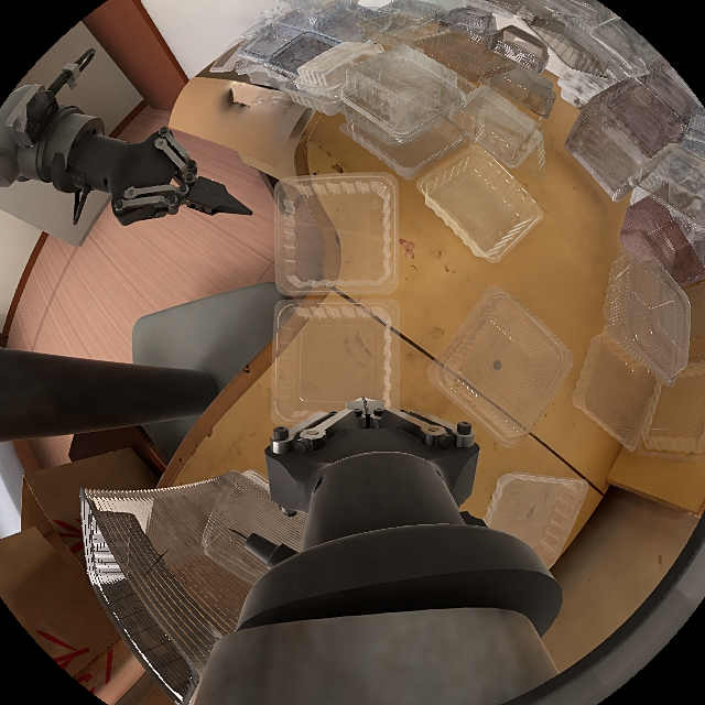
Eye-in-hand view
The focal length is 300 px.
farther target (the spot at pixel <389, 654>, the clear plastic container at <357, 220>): the clear plastic container at <357, 220>
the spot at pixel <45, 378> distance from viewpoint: 24.7 cm
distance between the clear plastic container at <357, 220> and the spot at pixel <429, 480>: 23.3 cm
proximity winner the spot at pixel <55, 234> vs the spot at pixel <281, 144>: the spot at pixel <281, 144>
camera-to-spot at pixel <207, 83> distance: 38.1 cm
